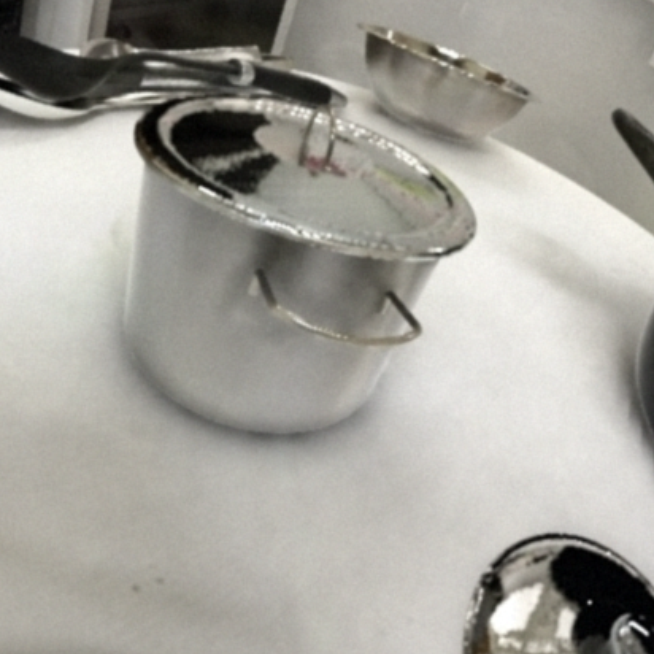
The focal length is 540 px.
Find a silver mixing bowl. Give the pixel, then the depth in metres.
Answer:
(470,103), 0.452 metres

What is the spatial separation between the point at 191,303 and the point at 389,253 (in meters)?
0.050

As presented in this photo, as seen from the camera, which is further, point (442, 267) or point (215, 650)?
point (442, 267)

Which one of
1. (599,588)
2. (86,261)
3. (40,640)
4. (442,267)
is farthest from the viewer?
(442,267)

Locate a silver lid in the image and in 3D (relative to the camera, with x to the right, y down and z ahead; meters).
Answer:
[364, 208], at (0.009, -0.029, 0.131)

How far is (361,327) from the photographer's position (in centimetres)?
13.6

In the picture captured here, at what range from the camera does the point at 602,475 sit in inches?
7.48

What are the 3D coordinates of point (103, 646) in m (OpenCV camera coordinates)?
(-0.046, 0.066, 0.093)

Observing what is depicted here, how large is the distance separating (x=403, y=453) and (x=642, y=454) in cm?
12.6

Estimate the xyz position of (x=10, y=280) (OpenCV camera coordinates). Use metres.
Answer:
(-0.111, -0.018, 0.168)

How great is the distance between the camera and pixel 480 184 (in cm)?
42.5

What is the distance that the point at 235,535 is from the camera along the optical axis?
12.6 cm

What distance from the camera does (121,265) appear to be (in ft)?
0.636

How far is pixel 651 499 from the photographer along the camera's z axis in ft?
0.619

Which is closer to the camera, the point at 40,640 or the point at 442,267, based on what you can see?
the point at 40,640

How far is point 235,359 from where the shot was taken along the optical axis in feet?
0.443

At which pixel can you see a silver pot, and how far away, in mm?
[257,340], 131 mm

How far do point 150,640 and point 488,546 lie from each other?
0.324 feet

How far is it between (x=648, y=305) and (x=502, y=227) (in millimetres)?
130

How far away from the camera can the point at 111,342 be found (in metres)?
0.162
